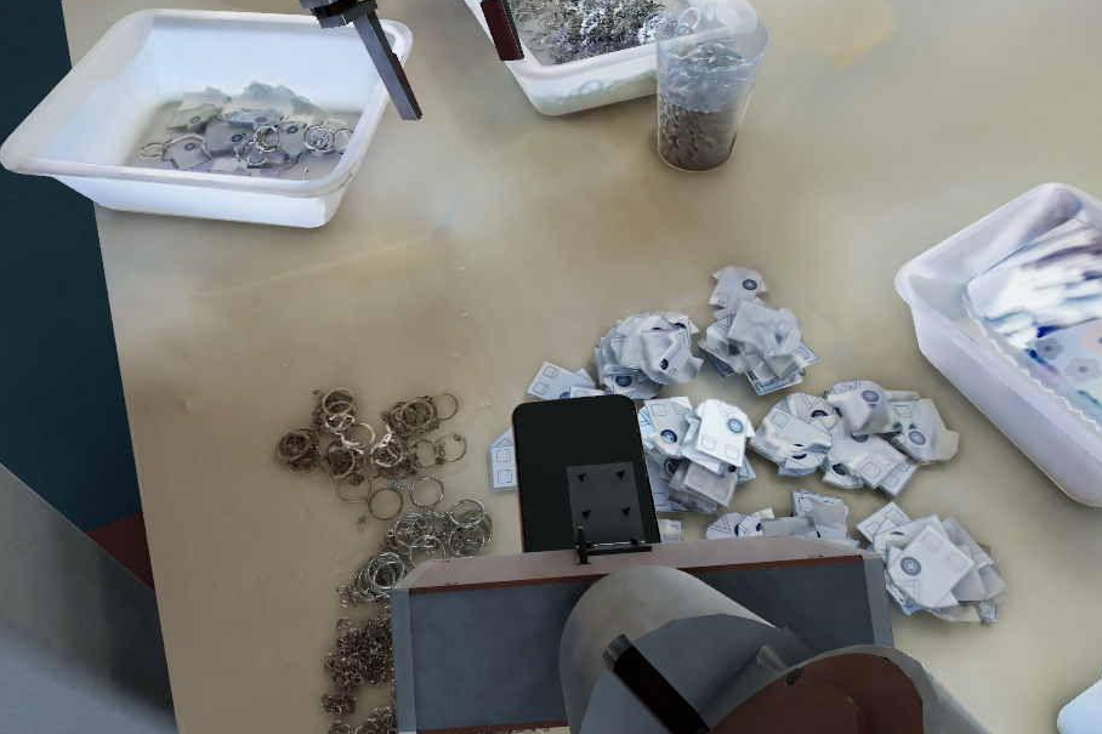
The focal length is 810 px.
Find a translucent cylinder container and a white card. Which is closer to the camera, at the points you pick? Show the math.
Translucent cylinder container: at (700, 113), depth: about 71.2 cm
White card: at (557, 379), depth: about 64.1 cm
Compare the depths: 64.1 < 71.2
Answer: white card
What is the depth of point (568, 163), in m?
0.795
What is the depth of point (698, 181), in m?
0.767
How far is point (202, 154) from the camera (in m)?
0.834
